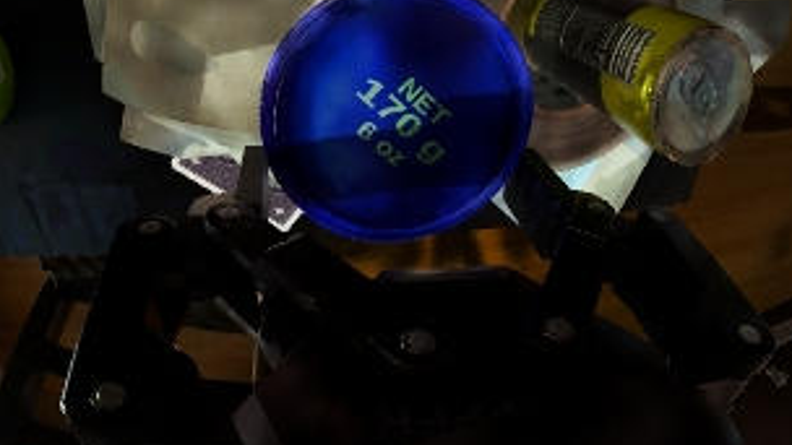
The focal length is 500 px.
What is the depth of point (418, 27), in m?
0.137
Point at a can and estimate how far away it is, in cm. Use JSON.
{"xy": [707, 84], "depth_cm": 14.5}
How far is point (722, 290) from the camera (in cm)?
8.9
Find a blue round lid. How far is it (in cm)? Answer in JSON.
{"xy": [353, 81], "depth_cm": 14.3}
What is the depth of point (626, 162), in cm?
29.8
